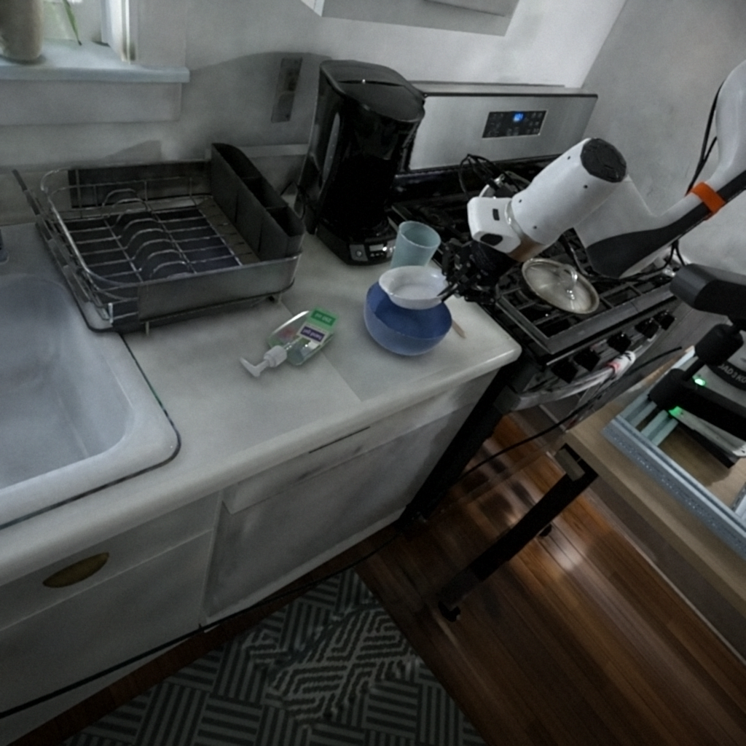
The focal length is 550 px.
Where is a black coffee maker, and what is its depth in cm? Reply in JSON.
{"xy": [337, 155], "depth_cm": 107.9}
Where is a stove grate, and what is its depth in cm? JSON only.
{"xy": [554, 344], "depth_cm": 114.3}
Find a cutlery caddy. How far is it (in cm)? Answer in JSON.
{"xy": [258, 207], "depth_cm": 96.6}
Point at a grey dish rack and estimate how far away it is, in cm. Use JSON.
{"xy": [258, 283], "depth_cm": 94.2}
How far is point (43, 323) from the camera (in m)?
0.944
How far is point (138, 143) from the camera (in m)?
1.035
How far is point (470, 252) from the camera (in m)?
0.877
